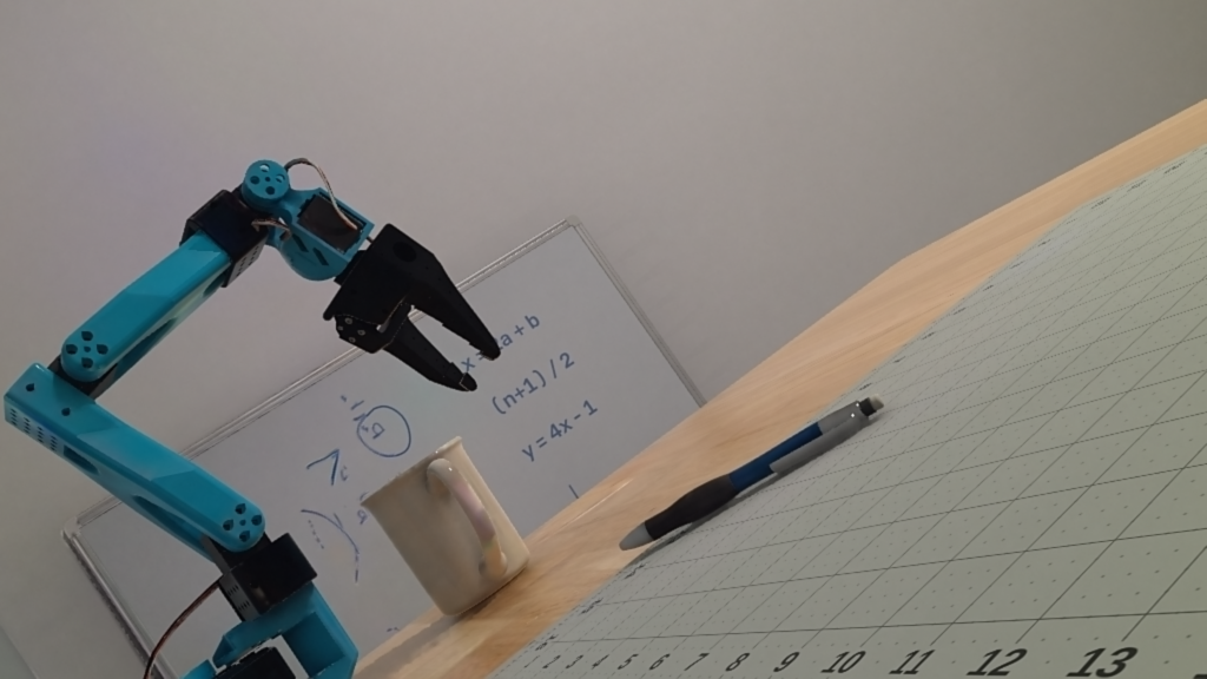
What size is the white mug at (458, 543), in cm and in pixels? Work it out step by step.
True size ≈ 9.5 cm
Edge pixels: (408, 469), (493, 594)
Apparent size = √((493 - 408)² + (594 - 469)²) = 151 px
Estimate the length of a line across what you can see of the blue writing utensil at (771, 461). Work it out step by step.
True size ≈ 13.6 cm
Edge pixels: (620, 548), (881, 398)
Apparent size = √((881 - 620)² + (548 - 398)²) = 301 px
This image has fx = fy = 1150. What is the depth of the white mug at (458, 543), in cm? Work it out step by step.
Depth = focal length × true size / apparent size = 1150 × 9.5 / 151 = 72.4 cm
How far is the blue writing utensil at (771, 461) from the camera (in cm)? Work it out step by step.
Depth = focal length × true size / apparent size = 1150 × 13.6 / 301 = 52.0 cm
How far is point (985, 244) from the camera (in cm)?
81.2
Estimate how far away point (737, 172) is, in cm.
204.7
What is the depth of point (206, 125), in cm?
173.7
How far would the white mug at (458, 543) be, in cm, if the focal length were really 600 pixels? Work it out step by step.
Depth = focal length × true size / apparent size = 600 × 9.5 / 151 = 37.7 cm
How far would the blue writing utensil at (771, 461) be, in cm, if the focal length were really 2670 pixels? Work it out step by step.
Depth = focal length × true size / apparent size = 2670 × 13.6 / 301 = 120.6 cm
